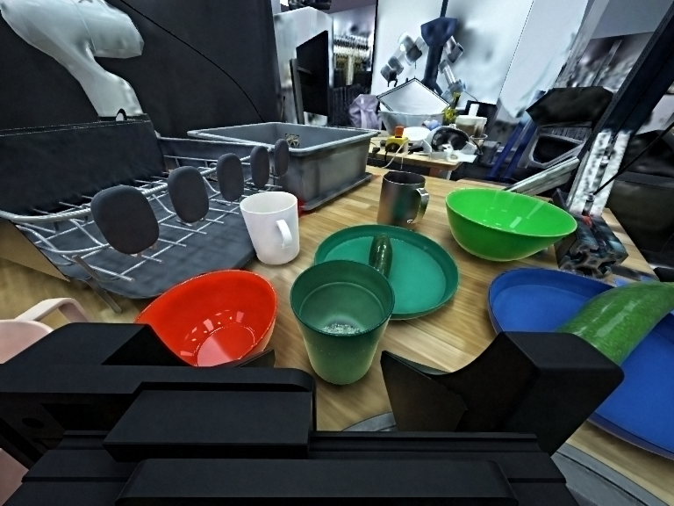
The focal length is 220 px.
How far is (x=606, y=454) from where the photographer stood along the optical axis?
0.491 feet

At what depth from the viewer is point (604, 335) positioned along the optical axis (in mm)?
174

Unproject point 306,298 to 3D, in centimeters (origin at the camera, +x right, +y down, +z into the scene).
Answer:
(-2.6, 3.8, 18.4)

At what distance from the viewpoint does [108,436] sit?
1.24 inches

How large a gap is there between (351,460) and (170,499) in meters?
0.022

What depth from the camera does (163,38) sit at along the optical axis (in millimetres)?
974

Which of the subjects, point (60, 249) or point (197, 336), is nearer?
point (197, 336)

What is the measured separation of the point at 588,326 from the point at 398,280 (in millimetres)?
166

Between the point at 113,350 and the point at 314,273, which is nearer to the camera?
the point at 113,350

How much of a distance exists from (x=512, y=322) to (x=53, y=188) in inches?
26.53

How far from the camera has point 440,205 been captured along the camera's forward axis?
1.594 feet

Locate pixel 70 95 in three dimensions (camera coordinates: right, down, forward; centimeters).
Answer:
(-100.6, -59.5, 82.6)

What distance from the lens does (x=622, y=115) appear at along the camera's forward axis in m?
0.348

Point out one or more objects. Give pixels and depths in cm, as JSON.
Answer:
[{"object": "green cup", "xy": [347, 292], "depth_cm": 20.3}, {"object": "white mug", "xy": [278, 236], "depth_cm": 28.0}, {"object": "bright green bowl", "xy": [524, 218], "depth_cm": 35.1}, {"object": "metal cup", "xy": [401, 206], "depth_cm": 35.9}]

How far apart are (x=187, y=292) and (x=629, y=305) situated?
15.86 inches

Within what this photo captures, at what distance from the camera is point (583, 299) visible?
25.9 centimetres

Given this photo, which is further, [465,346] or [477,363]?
[465,346]

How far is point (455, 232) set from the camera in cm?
32.9
